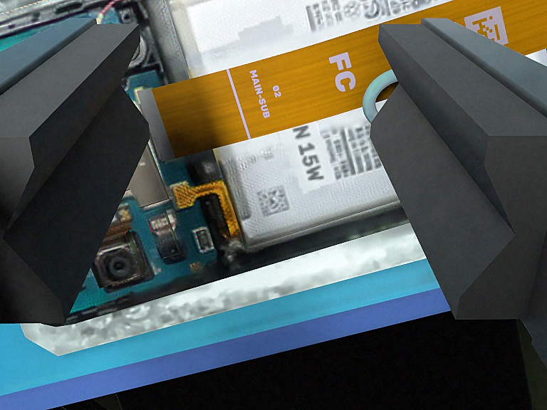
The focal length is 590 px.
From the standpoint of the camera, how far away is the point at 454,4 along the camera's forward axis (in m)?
0.132

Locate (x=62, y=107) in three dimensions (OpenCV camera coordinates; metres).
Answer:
(-0.022, -0.010, 0.062)

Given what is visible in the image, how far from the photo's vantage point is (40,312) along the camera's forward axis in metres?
0.062

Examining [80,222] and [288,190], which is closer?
[80,222]

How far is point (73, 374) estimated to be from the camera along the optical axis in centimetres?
16.0

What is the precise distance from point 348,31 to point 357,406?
410 mm

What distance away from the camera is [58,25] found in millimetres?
96

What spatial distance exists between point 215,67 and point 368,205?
0.158 feet

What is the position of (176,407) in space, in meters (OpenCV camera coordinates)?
(-0.079, 0.165, 0.480)

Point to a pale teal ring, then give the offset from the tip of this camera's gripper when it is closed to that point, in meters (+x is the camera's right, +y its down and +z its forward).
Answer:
[384, 80], offset (0.027, -0.005, 0.020)

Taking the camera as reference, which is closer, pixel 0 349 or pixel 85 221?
pixel 85 221

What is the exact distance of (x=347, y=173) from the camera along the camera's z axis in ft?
0.458

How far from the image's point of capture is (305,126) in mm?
137

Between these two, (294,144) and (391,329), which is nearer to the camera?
(294,144)

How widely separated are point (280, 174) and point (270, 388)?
0.374 m

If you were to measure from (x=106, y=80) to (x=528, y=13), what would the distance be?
0.099 m

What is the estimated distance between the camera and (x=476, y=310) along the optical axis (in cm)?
6.3

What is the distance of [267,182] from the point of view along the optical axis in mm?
139
